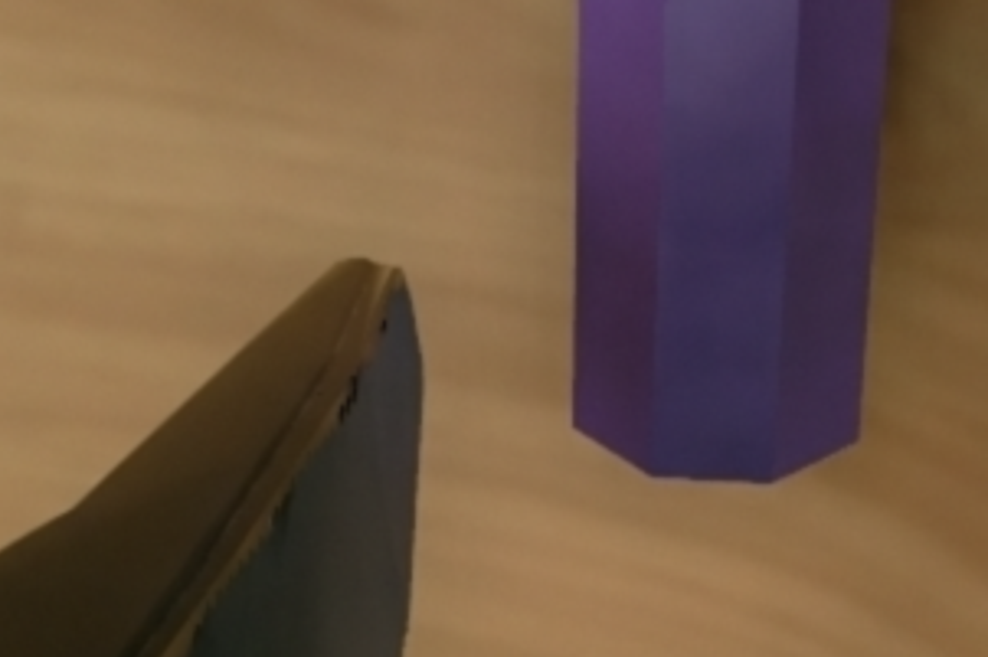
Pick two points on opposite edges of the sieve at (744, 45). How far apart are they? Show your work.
Actual span ≈ 1.6 cm
Endpoints: (579, 43), (886, 48)
Apparent span = sqrt((886 - 579)^2 + (48 - 43)^2) = 307 px
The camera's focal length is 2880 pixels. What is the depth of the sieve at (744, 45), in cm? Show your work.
Distance from the camera = focal length * actual span / apparent span = 2880 * 1.6 / 307 = 15.0 cm
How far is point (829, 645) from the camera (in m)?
0.19
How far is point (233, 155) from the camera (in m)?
0.17
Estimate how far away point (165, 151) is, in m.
0.17
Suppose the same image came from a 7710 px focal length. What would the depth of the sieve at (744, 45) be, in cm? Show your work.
Distance from the camera = focal length * actual span / apparent span = 7710 * 1.6 / 307 = 40.2 cm
